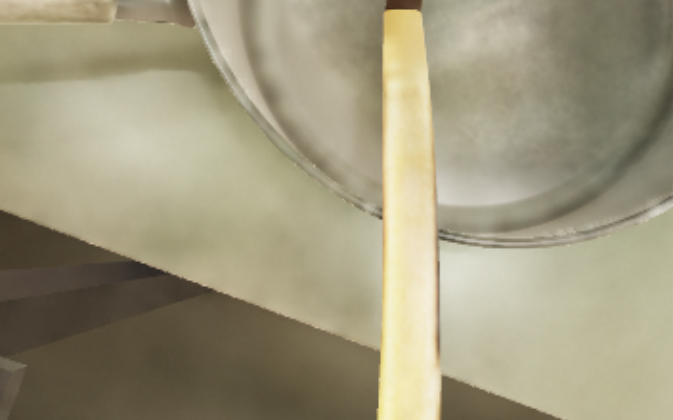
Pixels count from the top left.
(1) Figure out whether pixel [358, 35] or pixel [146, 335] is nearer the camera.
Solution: Pixel [358, 35]
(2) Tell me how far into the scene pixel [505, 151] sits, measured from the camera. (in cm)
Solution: Approximately 27 centimeters
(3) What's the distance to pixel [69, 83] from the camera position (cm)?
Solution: Approximately 28 centimeters
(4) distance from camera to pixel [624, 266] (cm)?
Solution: Approximately 27 centimeters
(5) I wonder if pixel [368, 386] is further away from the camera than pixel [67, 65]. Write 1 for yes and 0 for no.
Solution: 1
